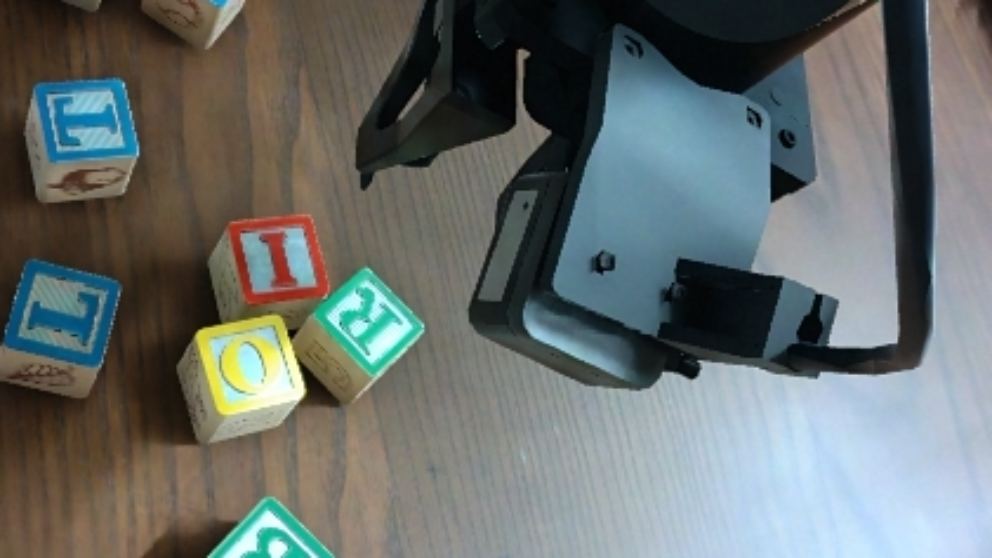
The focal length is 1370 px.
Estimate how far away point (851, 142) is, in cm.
62.1
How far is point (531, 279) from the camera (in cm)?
29.5
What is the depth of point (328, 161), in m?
0.52
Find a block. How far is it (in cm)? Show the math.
Position in the image: (250, 387)
Opposite edges: (184, 393), (296, 361)
Size in the image = √((296 - 184)² + (393 - 361)²) = 116 px
Real size ≈ 4.0 cm
Depth = focal length × real size / size in the image = 1370 × 4.0 / 116 = 47.2 cm
